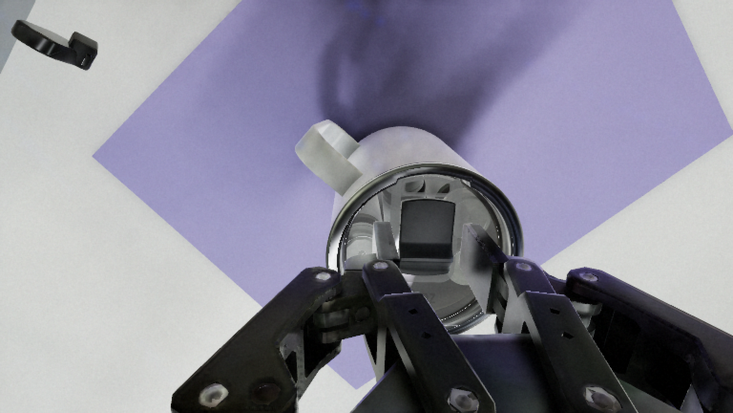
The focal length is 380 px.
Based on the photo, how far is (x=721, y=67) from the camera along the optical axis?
0.24 metres

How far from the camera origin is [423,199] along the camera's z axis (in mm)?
162

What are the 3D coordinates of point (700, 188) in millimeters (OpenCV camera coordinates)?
(235, -12, 268)

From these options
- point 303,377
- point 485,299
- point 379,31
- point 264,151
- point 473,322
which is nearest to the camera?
point 303,377

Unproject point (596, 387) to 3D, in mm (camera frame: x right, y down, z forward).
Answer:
(43, 34, 72)

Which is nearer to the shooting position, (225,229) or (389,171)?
(389,171)

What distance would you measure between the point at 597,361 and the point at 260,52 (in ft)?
0.73

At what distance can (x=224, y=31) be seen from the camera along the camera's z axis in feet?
0.72

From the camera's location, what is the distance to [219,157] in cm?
24.7

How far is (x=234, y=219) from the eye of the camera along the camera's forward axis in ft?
0.86

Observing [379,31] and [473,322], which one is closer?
[473,322]

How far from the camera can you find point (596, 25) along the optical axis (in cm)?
22.6

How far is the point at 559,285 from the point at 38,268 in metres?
0.33

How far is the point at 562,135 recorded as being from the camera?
0.25 m

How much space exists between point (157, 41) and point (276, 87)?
73mm

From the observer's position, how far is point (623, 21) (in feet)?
0.74

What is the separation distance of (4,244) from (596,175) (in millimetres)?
413

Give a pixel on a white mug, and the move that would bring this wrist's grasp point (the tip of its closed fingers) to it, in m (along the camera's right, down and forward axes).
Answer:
[324, 149], offset (-0.044, -0.040, -0.006)
